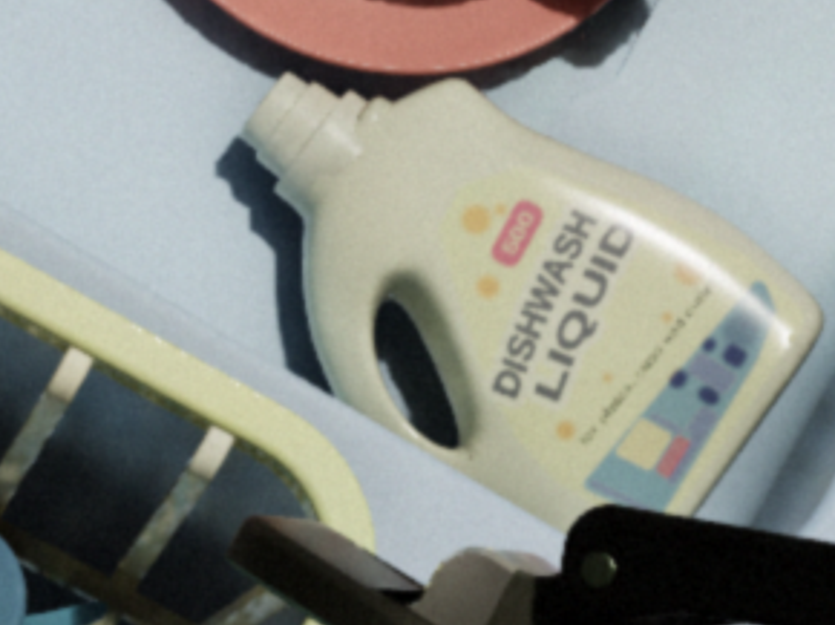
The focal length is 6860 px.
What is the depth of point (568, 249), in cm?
109.5
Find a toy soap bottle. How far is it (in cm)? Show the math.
Pixel: (646, 384)
Edge pixels: (242, 137), (750, 438)
Size in the image = √((750 - 242)² + (438 - 137)²) = 590 px
True size ≈ 9.5 cm
Distance = focal length · true size / size in the image = 6860 · 9.5 / 590 = 110.5 cm
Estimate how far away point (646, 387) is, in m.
1.093
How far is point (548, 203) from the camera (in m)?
1.096
